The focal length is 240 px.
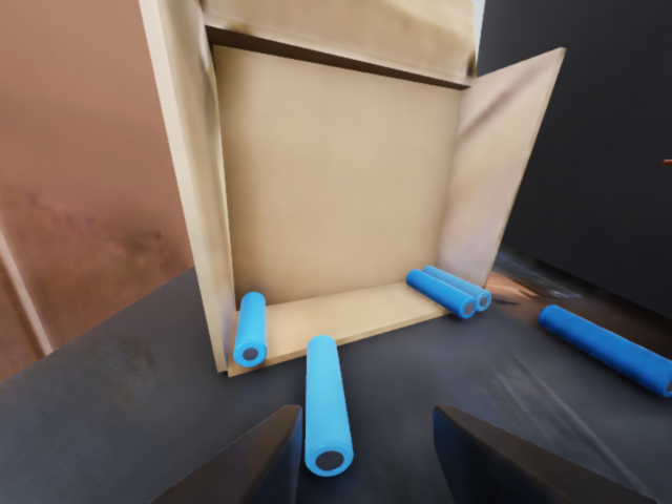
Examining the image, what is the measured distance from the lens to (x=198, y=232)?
0.272 feet

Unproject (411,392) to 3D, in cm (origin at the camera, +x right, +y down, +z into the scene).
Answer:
(3.1, 5.8, 10.1)

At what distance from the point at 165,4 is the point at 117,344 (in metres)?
0.154

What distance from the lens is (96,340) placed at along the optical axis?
0.446ft

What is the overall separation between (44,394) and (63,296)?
1.033ft

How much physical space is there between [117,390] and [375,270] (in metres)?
0.152

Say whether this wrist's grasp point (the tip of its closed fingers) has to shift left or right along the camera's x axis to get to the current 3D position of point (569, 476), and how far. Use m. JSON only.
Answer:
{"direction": "right", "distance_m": 0.023}

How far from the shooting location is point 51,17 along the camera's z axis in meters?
0.302

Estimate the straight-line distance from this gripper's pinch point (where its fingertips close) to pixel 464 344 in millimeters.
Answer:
92

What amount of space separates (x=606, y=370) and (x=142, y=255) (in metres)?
0.572

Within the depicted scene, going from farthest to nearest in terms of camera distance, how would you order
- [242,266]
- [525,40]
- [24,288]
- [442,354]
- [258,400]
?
[24,288] > [525,40] > [242,266] > [442,354] > [258,400]

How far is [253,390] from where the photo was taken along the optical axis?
0.337 feet

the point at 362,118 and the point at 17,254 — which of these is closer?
the point at 362,118

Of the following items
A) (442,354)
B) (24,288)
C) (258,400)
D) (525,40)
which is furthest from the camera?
(24,288)

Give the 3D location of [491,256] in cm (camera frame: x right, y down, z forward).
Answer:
(9.7, 0.3, 15.1)

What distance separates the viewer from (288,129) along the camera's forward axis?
5.11 inches

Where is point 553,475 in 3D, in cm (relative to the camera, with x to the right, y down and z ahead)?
(2.9, 2.9, 3.2)

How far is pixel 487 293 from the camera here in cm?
14.7

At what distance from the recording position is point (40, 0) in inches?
11.43

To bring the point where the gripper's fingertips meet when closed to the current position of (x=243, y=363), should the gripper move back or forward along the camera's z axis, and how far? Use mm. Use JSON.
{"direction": "forward", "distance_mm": 48}

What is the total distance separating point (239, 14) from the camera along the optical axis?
0.098m

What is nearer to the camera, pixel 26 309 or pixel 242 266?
pixel 242 266

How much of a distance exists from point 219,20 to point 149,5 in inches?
1.87

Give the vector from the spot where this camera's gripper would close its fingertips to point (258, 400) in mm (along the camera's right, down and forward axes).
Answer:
(-39, 17, 39)

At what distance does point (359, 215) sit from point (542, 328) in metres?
0.126

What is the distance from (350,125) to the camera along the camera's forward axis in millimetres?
140

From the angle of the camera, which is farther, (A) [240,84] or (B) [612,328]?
(B) [612,328]
